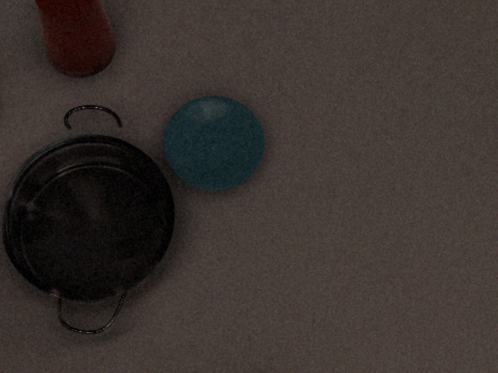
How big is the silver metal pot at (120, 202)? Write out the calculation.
True size ≈ 9.6 cm
Edges: (29, 281), (151, 159)
Size in pixels = √((151 − 29)² + (281 − 159)²) = 173 px
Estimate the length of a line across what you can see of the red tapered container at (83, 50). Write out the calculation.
True size ≈ 3.9 cm
Edges: (40, 32), (105, 11)
Size in pixels = √((105 − 40)² + (32 − 11)²) = 68 px
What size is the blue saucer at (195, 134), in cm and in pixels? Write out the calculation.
True size ≈ 6.0 cm
Edges: (179, 177), (248, 108)
Size in pixels = √((248 − 179)² + (177 − 108)²) = 98 px
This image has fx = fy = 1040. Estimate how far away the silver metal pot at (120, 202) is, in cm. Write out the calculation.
Depth = focal length × true size / size in pixels = 1040 × 9.6 / 173 = 57.7 cm
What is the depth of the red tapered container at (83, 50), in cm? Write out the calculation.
Depth = focal length × true size / size in pixels = 1040 × 3.9 / 68 = 59.6 cm
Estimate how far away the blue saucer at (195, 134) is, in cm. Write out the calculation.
Depth = focal length × true size / size in pixels = 1040 × 6.0 / 98 = 63.7 cm
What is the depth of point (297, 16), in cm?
64.9
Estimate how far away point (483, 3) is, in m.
0.652
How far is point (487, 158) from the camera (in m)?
0.620
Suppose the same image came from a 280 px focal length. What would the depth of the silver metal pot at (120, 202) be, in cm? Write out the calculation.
Depth = focal length × true size / size in pixels = 280 × 9.6 / 173 = 15.5 cm
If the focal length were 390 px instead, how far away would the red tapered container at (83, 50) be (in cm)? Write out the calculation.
Depth = focal length × true size / size in pixels = 390 × 3.9 / 68 = 22.4 cm
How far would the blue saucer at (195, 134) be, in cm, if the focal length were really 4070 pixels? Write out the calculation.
Depth = focal length × true size / size in pixels = 4070 × 6.0 / 98 = 249.2 cm
